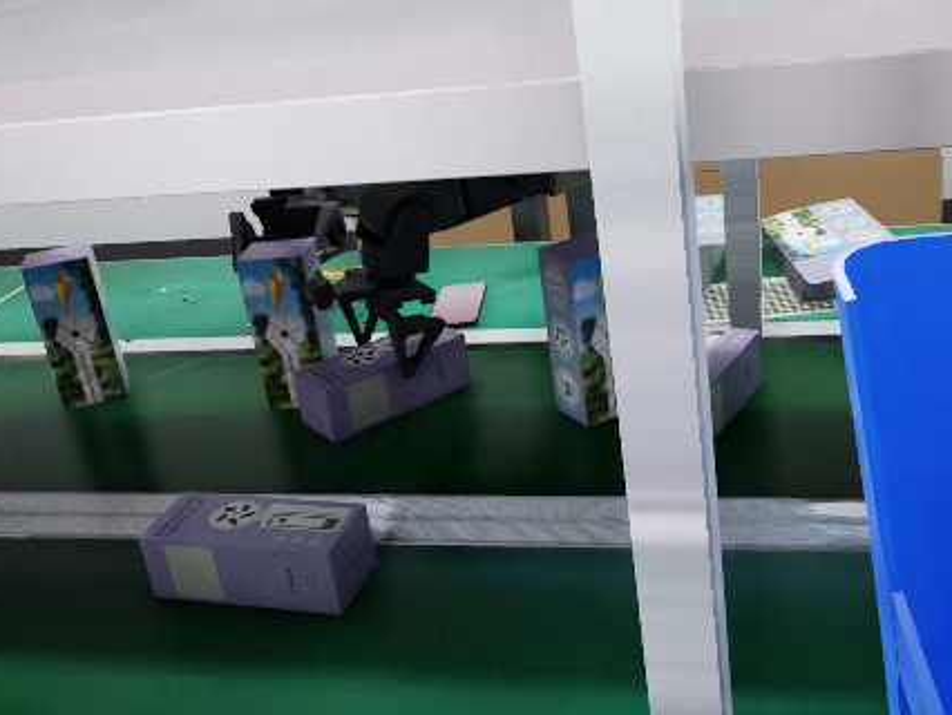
- Measured side to side, is the box at <65, 284> larger than 0.47ft?
- no
